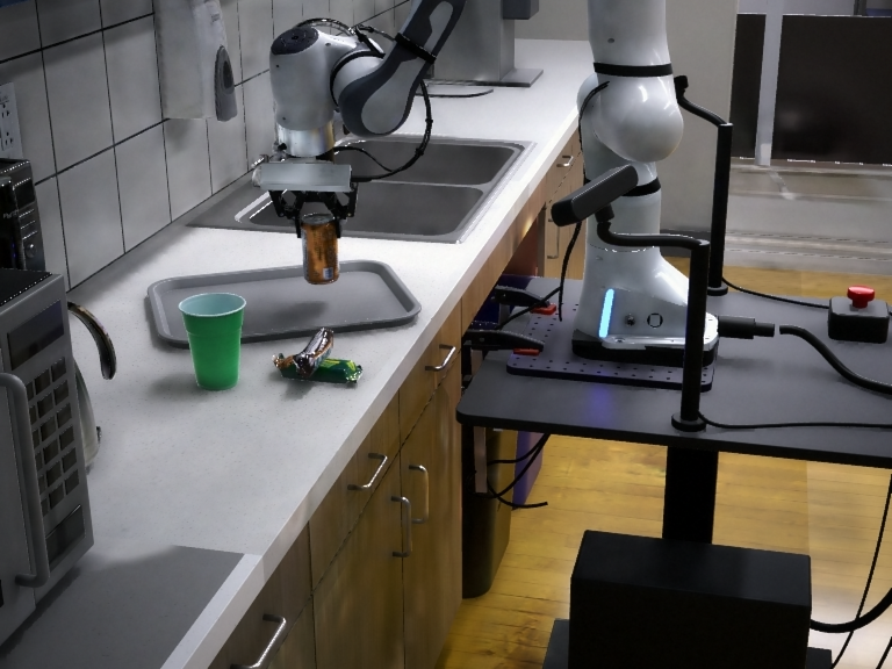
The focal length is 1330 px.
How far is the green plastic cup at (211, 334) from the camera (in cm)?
189.4
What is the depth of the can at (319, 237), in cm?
216.1
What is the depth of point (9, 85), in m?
2.001
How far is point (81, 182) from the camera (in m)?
2.244
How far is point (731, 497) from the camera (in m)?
3.303
